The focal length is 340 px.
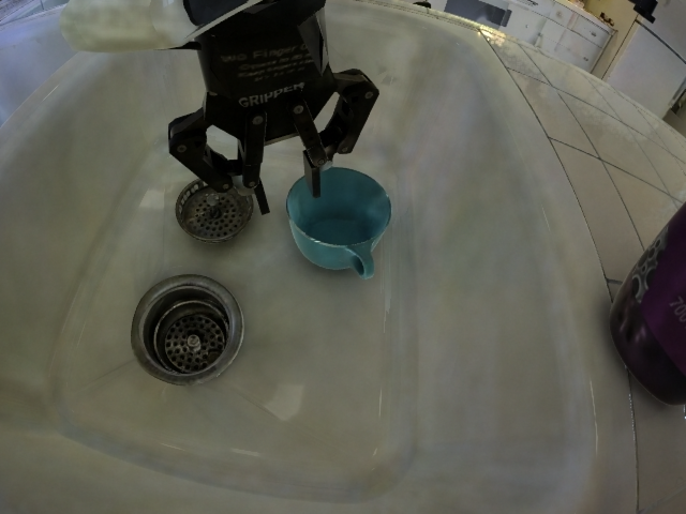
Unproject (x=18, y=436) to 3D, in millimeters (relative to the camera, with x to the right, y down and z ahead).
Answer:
(-212, 117, 125)

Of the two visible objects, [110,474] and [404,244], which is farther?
[404,244]

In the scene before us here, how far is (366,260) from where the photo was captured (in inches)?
11.01

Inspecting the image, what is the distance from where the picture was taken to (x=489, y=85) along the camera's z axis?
22.7cm

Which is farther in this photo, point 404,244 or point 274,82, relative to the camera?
point 404,244

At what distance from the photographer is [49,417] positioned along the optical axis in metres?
0.192

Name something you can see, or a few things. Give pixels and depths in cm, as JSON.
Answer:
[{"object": "sink strainer", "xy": [209, 213], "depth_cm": 34.0}, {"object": "blue cup", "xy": [356, 221], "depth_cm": 37.3}]

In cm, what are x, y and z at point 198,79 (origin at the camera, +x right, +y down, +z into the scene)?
(-17.5, -21.5, 34.7)

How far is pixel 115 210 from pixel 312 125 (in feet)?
0.883

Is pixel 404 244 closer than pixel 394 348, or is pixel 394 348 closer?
pixel 394 348

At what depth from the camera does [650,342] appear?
9.2 cm

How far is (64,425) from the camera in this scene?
19.9cm

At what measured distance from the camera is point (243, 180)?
22.5 centimetres

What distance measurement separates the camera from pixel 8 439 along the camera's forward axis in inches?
4.28

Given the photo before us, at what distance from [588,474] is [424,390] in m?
0.169

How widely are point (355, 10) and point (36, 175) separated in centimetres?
33.6

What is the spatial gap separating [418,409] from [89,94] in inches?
16.33

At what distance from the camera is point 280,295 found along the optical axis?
32.5 cm
